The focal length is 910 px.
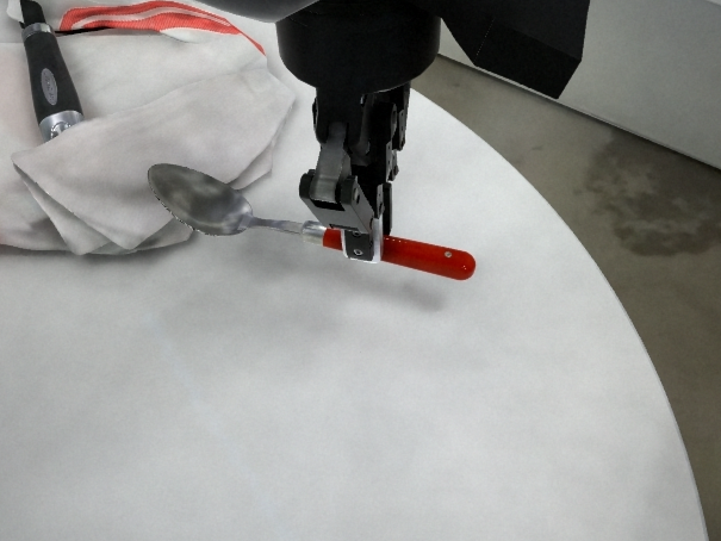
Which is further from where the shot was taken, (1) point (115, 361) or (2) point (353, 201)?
(1) point (115, 361)

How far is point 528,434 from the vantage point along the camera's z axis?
18.73 inches

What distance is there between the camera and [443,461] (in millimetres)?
462

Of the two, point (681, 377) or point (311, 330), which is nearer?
point (311, 330)

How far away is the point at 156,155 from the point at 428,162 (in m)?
0.182

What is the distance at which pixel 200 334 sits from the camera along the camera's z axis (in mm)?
510

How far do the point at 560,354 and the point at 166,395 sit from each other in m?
0.220

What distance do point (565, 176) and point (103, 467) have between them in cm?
140.4

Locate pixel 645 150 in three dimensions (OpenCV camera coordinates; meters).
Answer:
(0.561, -0.236, 1.790)

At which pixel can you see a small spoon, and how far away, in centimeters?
(205, 199), 53.3 centimeters

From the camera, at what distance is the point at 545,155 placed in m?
1.766

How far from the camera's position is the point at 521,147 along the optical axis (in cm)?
177.9

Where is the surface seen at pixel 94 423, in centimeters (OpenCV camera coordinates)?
(-13.8, 7.9, 46.8)

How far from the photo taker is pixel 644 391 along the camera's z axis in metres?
0.498

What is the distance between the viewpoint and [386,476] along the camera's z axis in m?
0.455

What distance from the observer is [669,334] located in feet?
4.851

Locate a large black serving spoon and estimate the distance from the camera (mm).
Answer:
(37, 35), 644 mm

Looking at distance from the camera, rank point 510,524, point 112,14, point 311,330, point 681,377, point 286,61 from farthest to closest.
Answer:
point 681,377, point 112,14, point 311,330, point 510,524, point 286,61

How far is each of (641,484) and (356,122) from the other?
233mm
